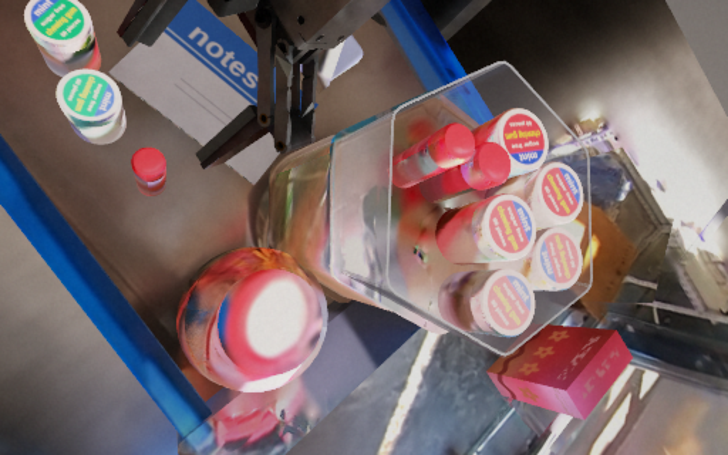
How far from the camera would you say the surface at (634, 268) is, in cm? 148.0 cm
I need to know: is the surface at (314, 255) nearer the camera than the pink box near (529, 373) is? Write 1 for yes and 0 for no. 1
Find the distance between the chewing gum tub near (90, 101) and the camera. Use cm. 41.8 cm
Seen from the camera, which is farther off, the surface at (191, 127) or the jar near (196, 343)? The surface at (191, 127)
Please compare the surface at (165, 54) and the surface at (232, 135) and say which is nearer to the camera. The surface at (232, 135)
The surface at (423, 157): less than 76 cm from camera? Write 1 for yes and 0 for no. 1
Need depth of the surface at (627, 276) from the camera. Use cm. 146.8 cm
